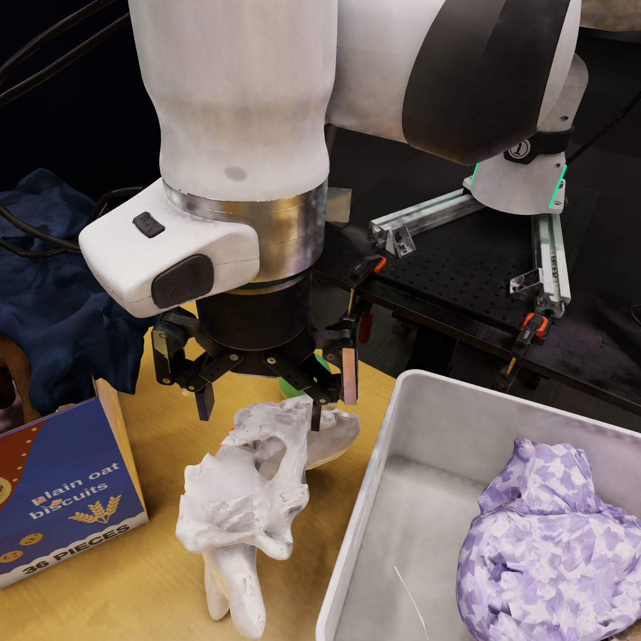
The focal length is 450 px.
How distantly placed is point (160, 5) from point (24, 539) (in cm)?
47.7

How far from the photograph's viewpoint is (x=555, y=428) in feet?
1.564

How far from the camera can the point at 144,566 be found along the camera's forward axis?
1.602 ft

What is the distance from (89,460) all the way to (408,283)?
1.689ft

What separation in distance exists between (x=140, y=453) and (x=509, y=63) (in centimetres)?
58.2

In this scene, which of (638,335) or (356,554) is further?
(638,335)

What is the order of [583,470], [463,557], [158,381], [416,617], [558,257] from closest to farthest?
[158,381]
[463,557]
[583,470]
[416,617]
[558,257]

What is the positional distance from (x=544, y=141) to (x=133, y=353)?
2.302ft

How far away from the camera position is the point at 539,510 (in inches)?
15.69

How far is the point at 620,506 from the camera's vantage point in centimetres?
51.0

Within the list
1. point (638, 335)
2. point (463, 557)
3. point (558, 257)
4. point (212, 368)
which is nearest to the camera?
point (212, 368)

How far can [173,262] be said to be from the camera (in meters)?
0.203

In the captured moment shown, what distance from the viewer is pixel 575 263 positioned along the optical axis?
831 millimetres

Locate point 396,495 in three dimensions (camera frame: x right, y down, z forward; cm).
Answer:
(9.5, 21.7, 55.8)

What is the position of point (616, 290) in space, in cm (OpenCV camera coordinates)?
(50.9, -5.2, 77.3)

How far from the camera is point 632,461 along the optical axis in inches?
18.39

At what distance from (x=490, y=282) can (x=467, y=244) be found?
11.8 centimetres

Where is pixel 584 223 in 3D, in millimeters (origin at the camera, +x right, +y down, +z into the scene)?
(541, -200, 923)

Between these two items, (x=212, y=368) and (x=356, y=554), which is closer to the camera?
(x=212, y=368)

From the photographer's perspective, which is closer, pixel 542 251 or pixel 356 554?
pixel 356 554

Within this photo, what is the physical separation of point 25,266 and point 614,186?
1242 millimetres

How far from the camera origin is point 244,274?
227 millimetres

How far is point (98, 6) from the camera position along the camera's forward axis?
27.4 centimetres
